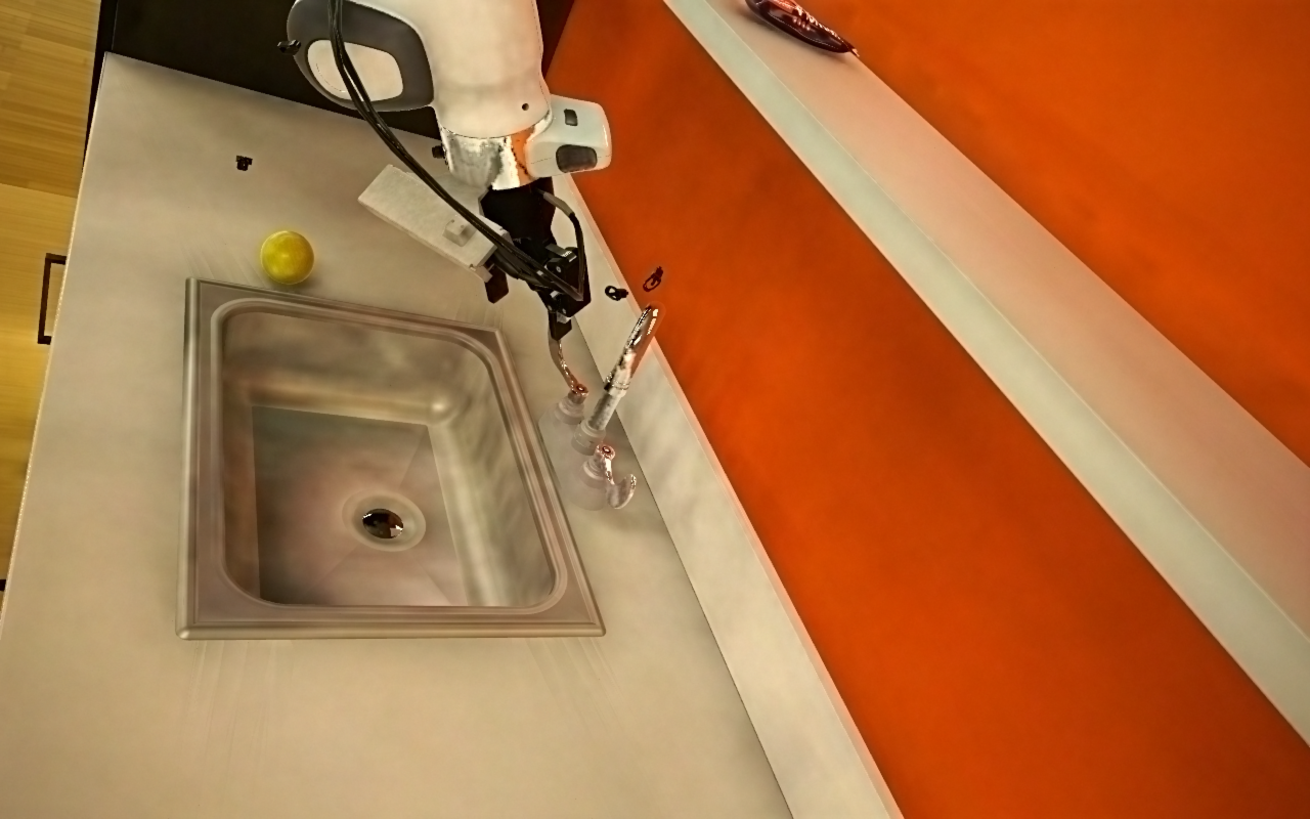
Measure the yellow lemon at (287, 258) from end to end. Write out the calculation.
Real size ≈ 6.1 cm
Edges: (287, 230), (287, 284)
Size in pixels = 284 - 230 = 54 px
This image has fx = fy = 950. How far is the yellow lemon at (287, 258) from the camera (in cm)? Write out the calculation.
Depth = focal length * real size / size in pixels = 950 * 6.1 / 54 = 107.3 cm
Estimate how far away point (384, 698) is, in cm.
75.2
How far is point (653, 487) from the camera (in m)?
1.100
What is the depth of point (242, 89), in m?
1.425
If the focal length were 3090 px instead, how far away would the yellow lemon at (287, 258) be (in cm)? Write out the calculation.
Depth = focal length * real size / size in pixels = 3090 * 6.1 / 54 = 349.1 cm
